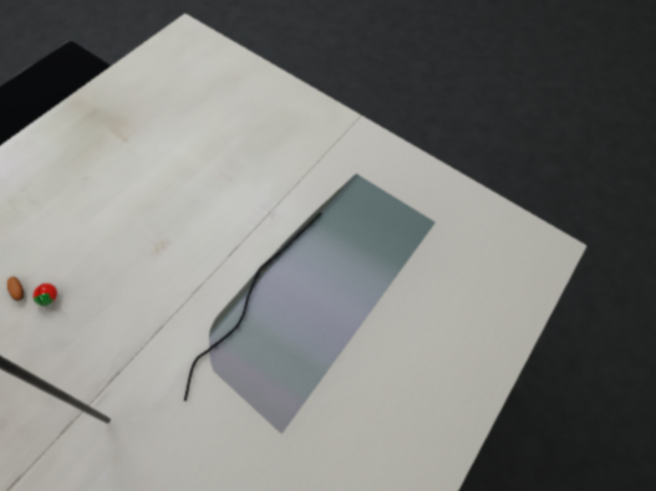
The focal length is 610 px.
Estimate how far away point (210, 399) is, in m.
1.026
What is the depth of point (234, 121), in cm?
138.8
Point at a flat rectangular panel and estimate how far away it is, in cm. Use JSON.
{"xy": [295, 297], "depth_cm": 114.2}
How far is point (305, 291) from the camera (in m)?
1.151
